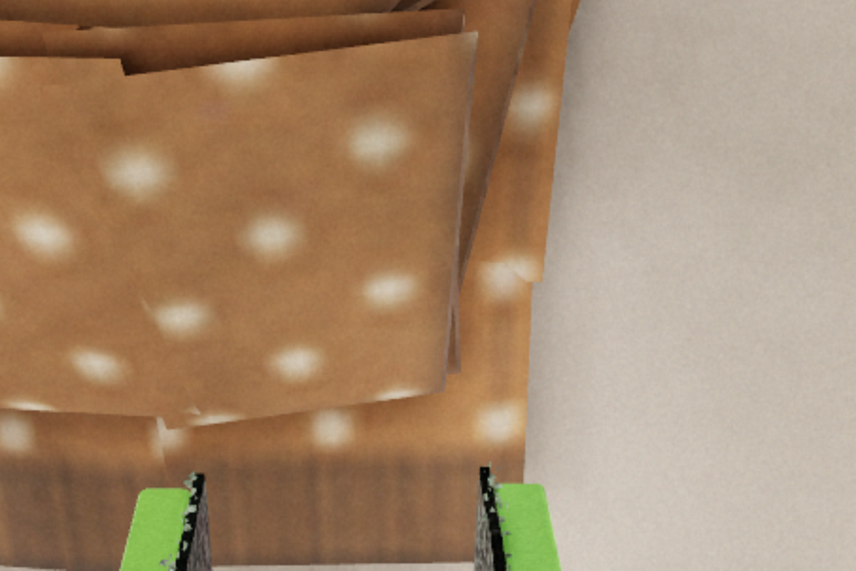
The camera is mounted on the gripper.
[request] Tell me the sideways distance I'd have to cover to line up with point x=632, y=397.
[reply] Right 2.5 inches.
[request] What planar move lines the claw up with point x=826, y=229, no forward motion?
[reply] Right 4.0 inches, up 0.2 inches.
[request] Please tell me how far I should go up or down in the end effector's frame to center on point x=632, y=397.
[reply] Down 1.5 inches.
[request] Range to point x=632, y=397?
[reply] About 9.9 inches.
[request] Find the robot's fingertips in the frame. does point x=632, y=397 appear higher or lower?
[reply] Higher.
